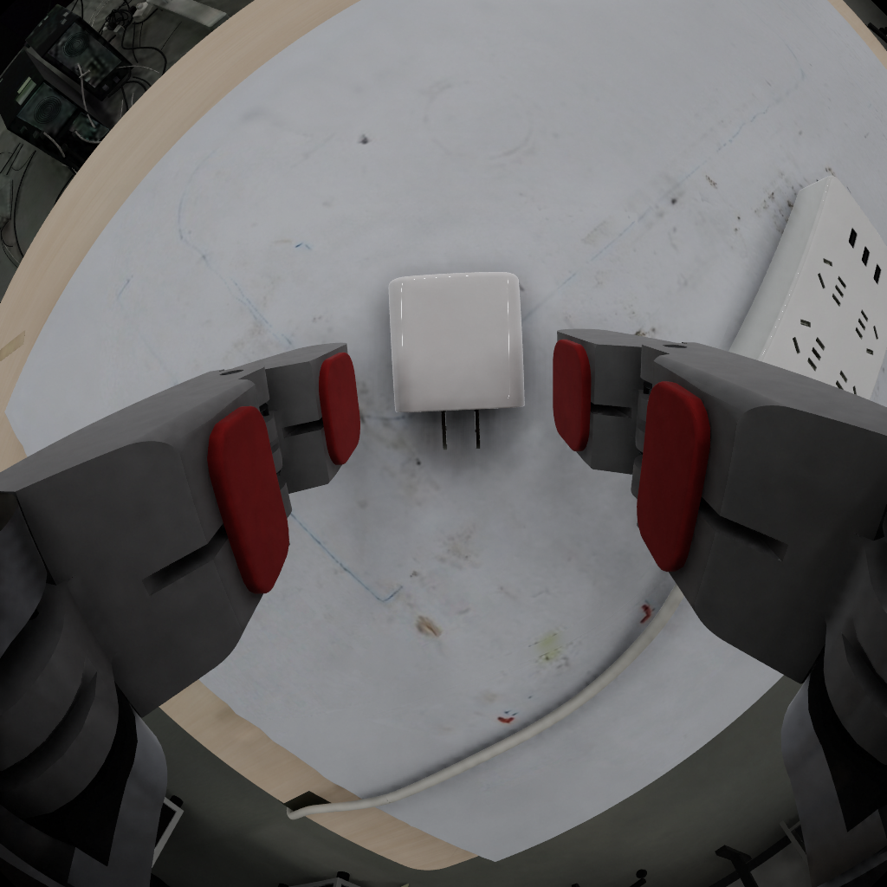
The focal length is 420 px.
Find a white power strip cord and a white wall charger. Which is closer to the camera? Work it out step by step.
White power strip cord: at (564, 713), depth ≈ 19.1 cm
White wall charger: at (469, 331), depth ≈ 14.4 cm
Comparison: 14.4 < 19.1
Closer to the camera: white wall charger
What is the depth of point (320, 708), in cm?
20.1
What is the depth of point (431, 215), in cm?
16.6
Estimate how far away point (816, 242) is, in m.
0.134
